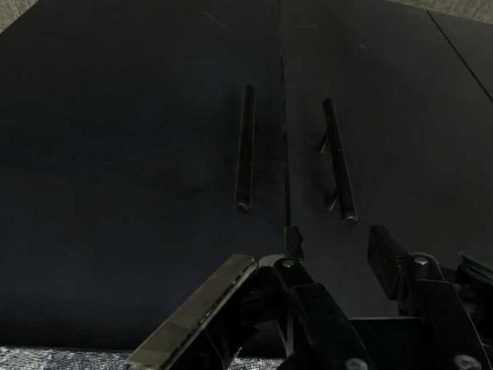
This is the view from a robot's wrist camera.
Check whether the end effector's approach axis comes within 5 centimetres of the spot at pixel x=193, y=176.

no

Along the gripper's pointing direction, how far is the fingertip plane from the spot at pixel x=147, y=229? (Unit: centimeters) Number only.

6.3

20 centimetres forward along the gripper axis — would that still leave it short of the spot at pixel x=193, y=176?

no

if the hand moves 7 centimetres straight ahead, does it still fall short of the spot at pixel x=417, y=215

yes

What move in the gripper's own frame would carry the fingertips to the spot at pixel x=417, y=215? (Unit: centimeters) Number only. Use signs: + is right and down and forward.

[10.1, 3.4, 12.2]

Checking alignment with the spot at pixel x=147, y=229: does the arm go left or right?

left

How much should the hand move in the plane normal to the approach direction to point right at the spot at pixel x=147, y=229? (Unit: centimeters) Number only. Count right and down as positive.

[-12.4, 2.0]

